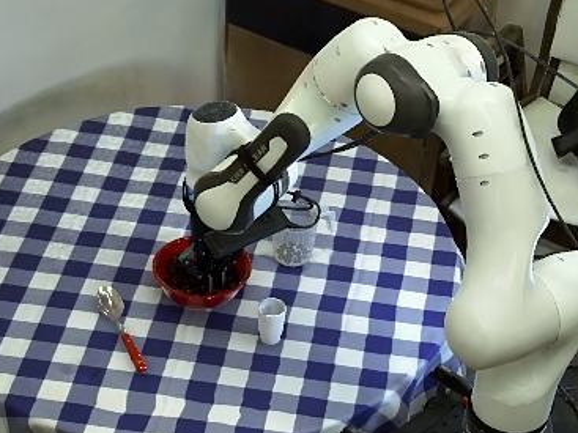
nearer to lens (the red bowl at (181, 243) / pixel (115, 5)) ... the red bowl at (181, 243)
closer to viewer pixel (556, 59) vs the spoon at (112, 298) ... the spoon at (112, 298)
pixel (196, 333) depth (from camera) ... 2.4 m
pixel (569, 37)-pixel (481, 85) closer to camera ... pixel (481, 85)
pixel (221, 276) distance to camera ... 2.4 m
